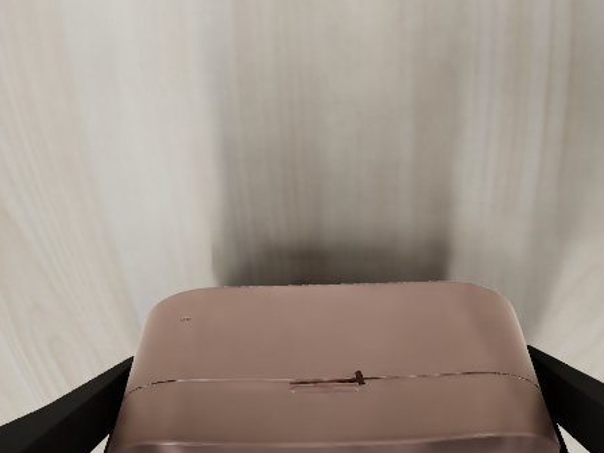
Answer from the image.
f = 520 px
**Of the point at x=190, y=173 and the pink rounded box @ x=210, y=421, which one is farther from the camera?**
The point at x=190, y=173.

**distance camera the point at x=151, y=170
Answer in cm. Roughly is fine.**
Approximately 13cm.

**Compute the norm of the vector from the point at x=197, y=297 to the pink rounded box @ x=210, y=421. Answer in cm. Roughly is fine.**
Approximately 3cm.

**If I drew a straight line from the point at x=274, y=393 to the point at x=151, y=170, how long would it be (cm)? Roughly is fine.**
Approximately 7cm.

